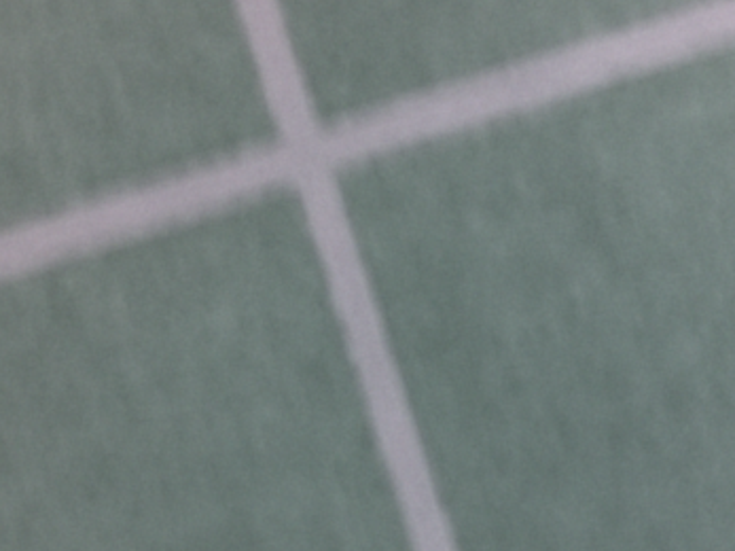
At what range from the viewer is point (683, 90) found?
15.8 centimetres

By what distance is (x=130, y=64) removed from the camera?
16.3 cm

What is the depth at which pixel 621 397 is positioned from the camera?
0.517 ft

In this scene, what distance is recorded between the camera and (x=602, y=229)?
0.16m

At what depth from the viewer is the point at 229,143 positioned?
162 mm

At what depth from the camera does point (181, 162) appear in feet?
0.53

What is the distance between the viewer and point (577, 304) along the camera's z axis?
0.519 ft

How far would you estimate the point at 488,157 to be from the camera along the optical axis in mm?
159
